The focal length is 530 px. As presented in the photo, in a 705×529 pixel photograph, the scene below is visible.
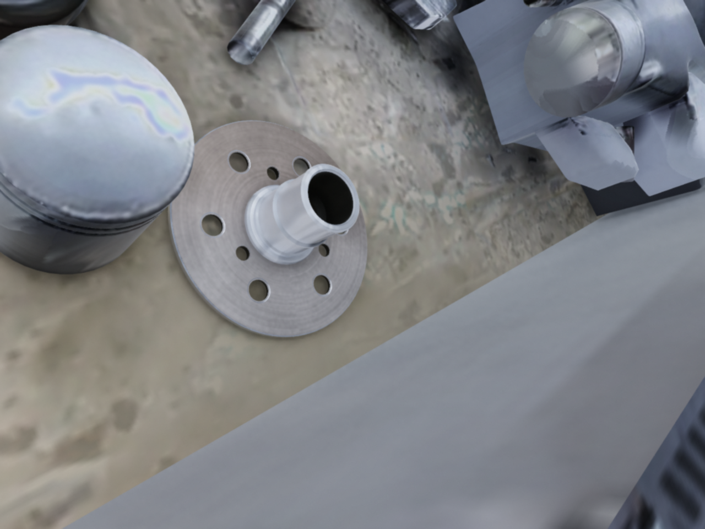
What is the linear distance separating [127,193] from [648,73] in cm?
28.7

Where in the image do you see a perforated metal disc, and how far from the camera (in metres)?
(285, 232), 0.227 metres

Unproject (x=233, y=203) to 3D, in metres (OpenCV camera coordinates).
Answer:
(-0.054, -0.028, 0.238)

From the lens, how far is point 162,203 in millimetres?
156

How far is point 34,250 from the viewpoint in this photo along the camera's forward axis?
6.63 inches

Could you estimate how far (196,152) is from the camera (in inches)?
9.13

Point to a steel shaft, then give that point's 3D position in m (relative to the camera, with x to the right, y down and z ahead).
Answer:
(266, 20), at (-0.042, -0.121, 0.261)

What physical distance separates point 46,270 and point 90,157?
65mm

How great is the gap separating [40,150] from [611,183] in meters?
0.333

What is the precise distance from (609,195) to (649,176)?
0.250ft

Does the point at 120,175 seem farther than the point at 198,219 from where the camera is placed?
No

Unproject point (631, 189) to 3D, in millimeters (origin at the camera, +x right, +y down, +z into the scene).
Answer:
(224, -60, 422)

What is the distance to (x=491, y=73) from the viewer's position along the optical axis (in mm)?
362

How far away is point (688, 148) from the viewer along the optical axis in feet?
1.101

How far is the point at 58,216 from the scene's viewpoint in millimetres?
141

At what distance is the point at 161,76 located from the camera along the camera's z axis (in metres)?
0.165

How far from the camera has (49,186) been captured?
13.7 centimetres

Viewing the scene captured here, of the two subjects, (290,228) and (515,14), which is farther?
(515,14)

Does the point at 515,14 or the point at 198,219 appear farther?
the point at 515,14
